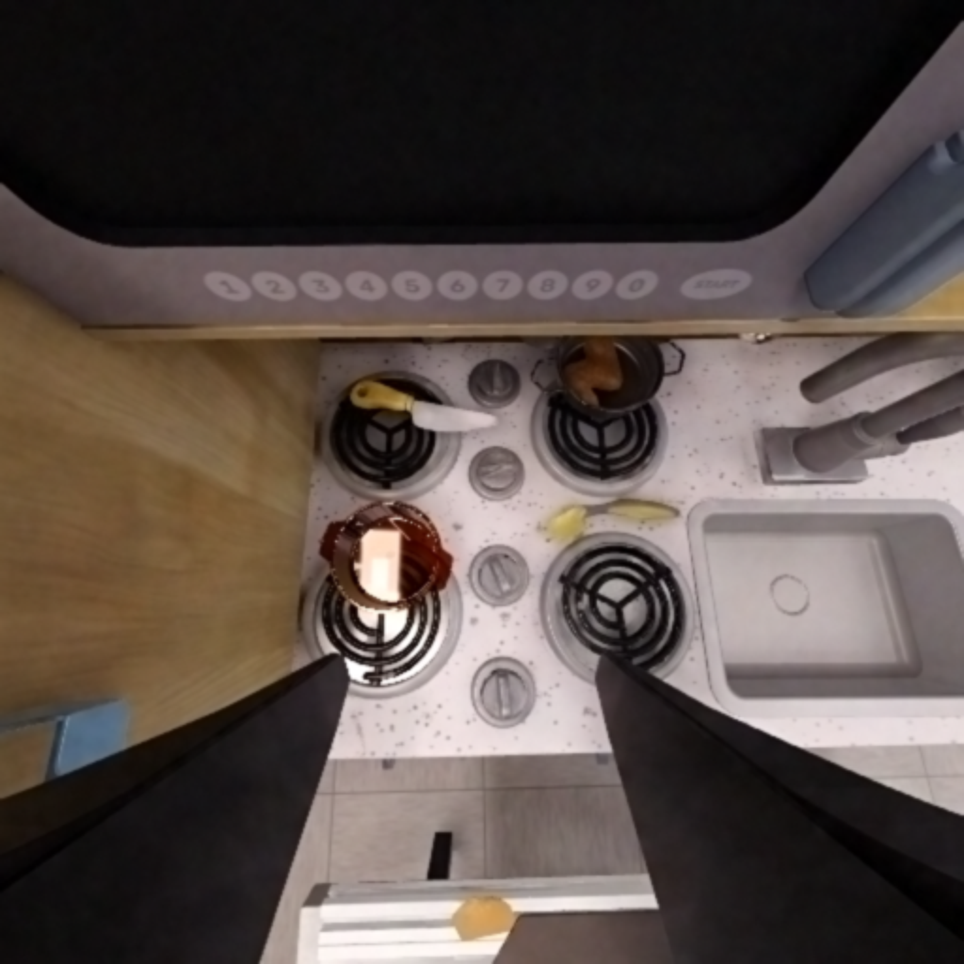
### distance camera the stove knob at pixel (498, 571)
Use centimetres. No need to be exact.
~36 cm

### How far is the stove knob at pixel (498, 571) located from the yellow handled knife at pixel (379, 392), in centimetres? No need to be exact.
~19 cm

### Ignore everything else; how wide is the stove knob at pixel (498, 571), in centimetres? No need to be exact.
~4 cm

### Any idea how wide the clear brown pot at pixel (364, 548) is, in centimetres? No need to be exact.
~9 cm

